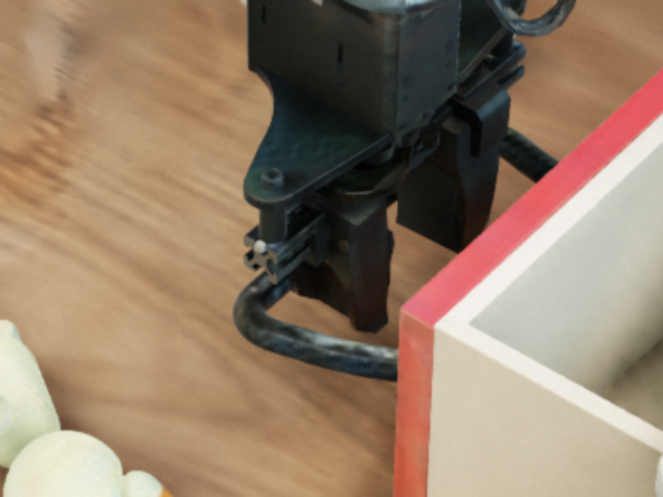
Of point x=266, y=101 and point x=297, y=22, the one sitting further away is point x=266, y=101.
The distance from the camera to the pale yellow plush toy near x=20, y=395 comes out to 28 inches.
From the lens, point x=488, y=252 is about 26 inches away.
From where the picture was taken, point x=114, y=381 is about 29 inches away.
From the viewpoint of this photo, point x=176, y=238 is 31 inches away.
